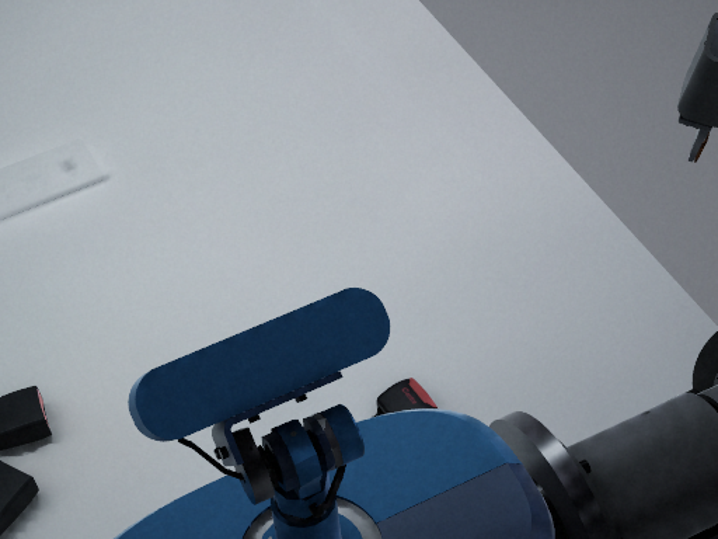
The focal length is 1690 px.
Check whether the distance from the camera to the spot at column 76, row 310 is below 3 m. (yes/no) Yes.
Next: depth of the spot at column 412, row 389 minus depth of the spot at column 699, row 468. ~0.52 m.
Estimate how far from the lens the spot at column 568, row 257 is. ~1.83 m.
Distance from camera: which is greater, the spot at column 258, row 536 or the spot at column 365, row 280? The spot at column 365, row 280.
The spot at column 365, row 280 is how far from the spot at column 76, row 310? ~0.31 m.
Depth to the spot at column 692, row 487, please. ~1.16 m.
